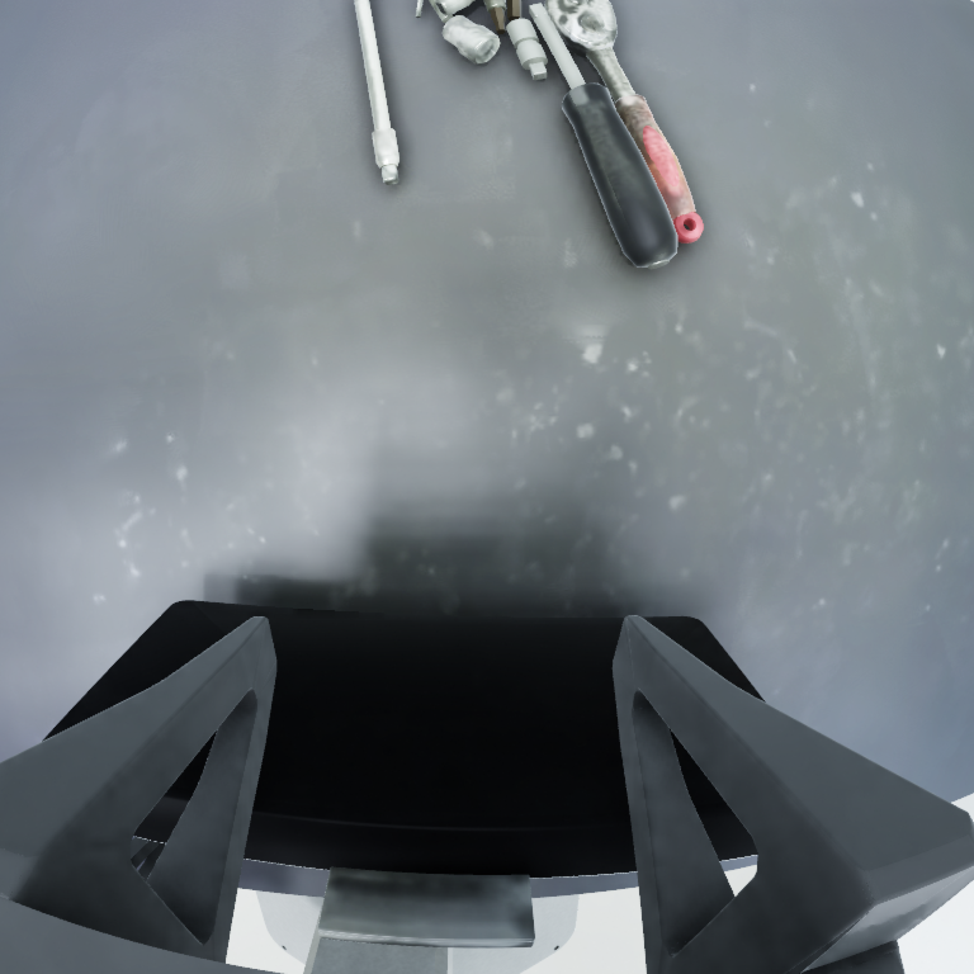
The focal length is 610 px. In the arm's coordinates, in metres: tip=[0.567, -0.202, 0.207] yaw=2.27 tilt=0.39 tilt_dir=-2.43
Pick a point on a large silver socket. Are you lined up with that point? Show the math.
Large silver socket: at (474, 36)
Going straight down, the gripper lands at: (447, 520)
Gap right in the picture: about 0.011 m
Gap up in the picture: about 0.220 m
Picture right, in the arm's axes = (cos(yaw), sin(yaw)) = (cos(2.27), sin(2.27)) = (-0.644, 0.765)
Picture up, in the arm's axes = (-sin(yaw), cos(yaw)) = (-0.765, -0.644)
Move = gap right * picture right + gap up * picture up = 0.011 * (-0.644, 0.765) + 0.220 * (-0.765, -0.644) = (-0.175, -0.133) m
New position = tip + move = (0.567, -0.202) + (-0.175, -0.133) = (0.392, -0.335) m
Distance to move = sqrt((-0.175)^2 + (-0.133)^2) = 0.220 m
Lined up (within 0.02 m)? 0.220 >= 0.02, so no
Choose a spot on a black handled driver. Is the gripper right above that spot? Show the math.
Black handled driver: at (632, 192)
Going straight down, the gripper lands at: (447, 520)
Gap right in the picture: about 0.075 m
Gap up in the picture: about 0.141 m
Picture right, in the arm's axes = (cos(yaw), sin(yaw)) = (cos(2.27), sin(2.27)) = (-0.644, 0.765)
Picture up, in the arm's axes = (-sin(yaw), cos(yaw)) = (-0.765, -0.644)
Move = gap right * picture right + gap up * picture up = 0.075 * (-0.644, 0.765) + 0.141 * (-0.765, -0.644) = (-0.156, -0.033) m
New position = tip + move = (0.567, -0.202) + (-0.156, -0.033) = (0.411, -0.235) m
Distance to move = sqrt((-0.156)^2 + (-0.033)^2) = 0.159 m
Lined up (within 0.02 m)? 0.159 >= 0.02, so no
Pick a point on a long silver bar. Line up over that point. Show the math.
Long silver bar: at (388, 161)
Going straight down, the gripper lands at: (447, 520)
Gap right in the picture: about -0.027 m
Gap up in the picture: about 0.157 m
Picture right, in the arm's axes = (cos(yaw), sin(yaw)) = (cos(2.27), sin(2.27)) = (-0.644, 0.765)
Picture up, in the arm's axes = (-sin(yaw), cos(yaw)) = (-0.765, -0.644)
Move = gap right * picture right + gap up * picture up = -0.027 * (-0.644, 0.765) + 0.157 * (-0.765, -0.644) = (-0.103, -0.122) m
New position = tip + move = (0.567, -0.202) + (-0.103, -0.122) = (0.464, -0.324) m
Distance to move = sqrt((-0.103)^2 + (-0.122)^2) = 0.160 m
Lined up before the move (within 0.02 m)? 0.160 >= 0.02, so no
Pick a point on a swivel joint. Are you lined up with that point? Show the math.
Swivel joint: at (524, 31)
Going straight down, the gripper lands at: (447, 520)
Gap right in the picture: about 0.035 m
Gap up in the picture: about 0.229 m
Picture right, in the arm's axes = (cos(yaw), sin(yaw)) = (cos(2.27), sin(2.27)) = (-0.644, 0.765)
Picture up, in the arm's axes = (-sin(yaw), cos(yaw)) = (-0.765, -0.644)
Move = gap right * picture right + gap up * picture up = 0.035 * (-0.644, 0.765) + 0.229 * (-0.765, -0.644) = (-0.198, -0.121) m
New position = tip + move = (0.567, -0.202) + (-0.198, -0.121) = (0.369, -0.323) m
Distance to move = sqrt((-0.198)^2 + (-0.121)^2) = 0.232 m
Lined up (within 0.02 m)? 0.232 >= 0.02, so no
